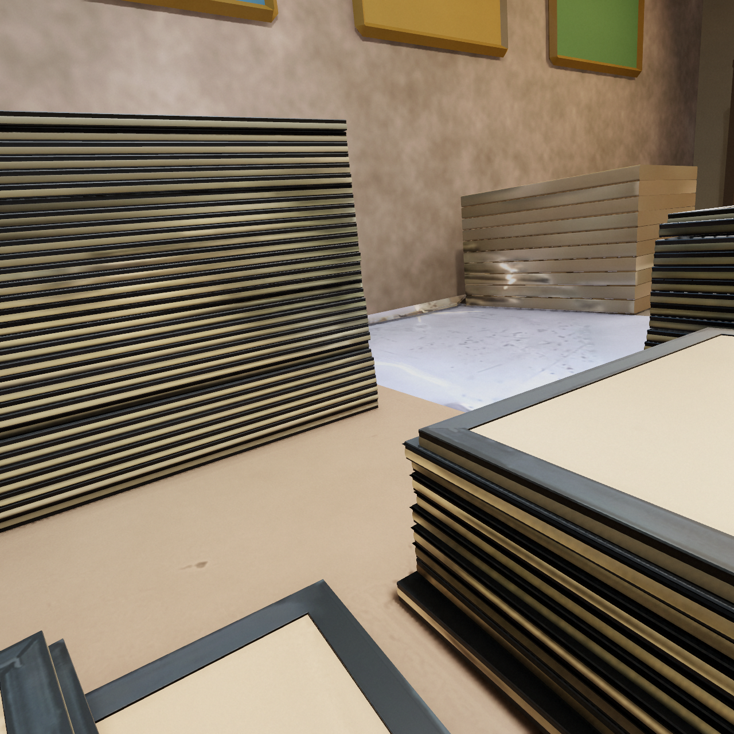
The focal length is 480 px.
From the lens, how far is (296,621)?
25.5 cm

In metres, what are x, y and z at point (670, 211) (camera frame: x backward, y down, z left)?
(-1.118, -0.358, -0.701)

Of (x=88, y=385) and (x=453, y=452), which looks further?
(x=88, y=385)

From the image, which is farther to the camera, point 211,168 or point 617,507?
point 211,168

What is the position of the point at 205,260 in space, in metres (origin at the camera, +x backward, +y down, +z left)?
(-0.506, -0.112, 0.169)

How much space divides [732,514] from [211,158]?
50.6 cm

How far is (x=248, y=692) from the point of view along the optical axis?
21.8cm

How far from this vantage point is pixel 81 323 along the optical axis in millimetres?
458

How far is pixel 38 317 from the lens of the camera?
1.440 ft

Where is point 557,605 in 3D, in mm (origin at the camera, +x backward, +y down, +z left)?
(-209, 103, -82)

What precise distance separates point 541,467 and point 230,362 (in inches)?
15.76

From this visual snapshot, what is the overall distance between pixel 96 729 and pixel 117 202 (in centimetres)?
41.8

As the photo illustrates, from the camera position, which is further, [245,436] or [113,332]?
[245,436]

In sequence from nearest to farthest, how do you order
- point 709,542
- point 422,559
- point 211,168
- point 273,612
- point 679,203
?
point 709,542 → point 273,612 → point 422,559 → point 211,168 → point 679,203

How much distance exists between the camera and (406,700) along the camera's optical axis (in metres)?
0.204

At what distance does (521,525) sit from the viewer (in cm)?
21.8

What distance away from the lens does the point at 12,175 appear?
0.413m

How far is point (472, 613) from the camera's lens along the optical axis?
0.263 m

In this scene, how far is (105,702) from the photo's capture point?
219 millimetres

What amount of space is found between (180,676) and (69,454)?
0.311m

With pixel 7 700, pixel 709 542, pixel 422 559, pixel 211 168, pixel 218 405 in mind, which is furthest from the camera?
pixel 218 405

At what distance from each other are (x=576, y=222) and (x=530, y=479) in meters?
1.078

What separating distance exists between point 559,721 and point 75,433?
0.452 m
